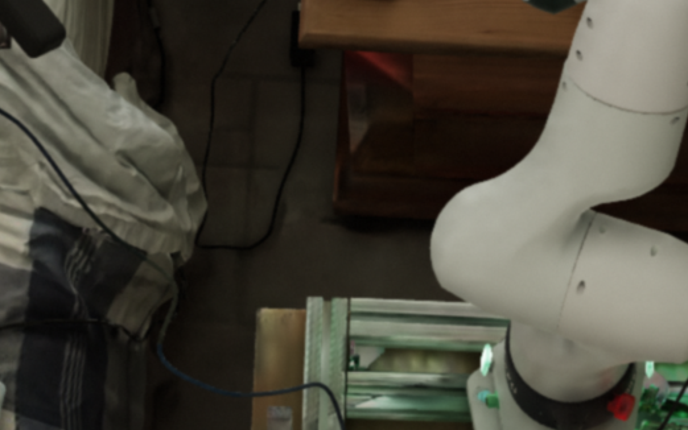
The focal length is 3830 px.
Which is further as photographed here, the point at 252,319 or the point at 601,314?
the point at 252,319

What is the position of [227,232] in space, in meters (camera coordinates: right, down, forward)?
(-0.135, 0.021, 4.443)

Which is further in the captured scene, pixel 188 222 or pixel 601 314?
pixel 188 222

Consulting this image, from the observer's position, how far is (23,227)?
149.12 inches

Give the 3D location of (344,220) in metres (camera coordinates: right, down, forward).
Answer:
(0.000, 0.007, 4.444)

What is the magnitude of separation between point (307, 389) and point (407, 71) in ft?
1.811

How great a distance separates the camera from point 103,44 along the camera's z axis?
13.590ft

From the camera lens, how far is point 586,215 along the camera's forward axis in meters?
3.235

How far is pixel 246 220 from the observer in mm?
4447

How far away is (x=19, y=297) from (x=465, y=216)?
2.243 feet

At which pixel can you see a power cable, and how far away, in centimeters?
(304, 57), 447.2 centimeters

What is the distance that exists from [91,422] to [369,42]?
0.472m

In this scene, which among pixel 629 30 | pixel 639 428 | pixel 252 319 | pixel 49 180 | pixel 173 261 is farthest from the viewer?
pixel 252 319

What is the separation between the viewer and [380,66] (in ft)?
13.191

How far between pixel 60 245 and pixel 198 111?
710 millimetres

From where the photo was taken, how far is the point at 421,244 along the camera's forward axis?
14.542ft

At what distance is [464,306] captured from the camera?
3613 mm

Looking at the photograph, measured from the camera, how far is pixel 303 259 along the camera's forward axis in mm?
4430
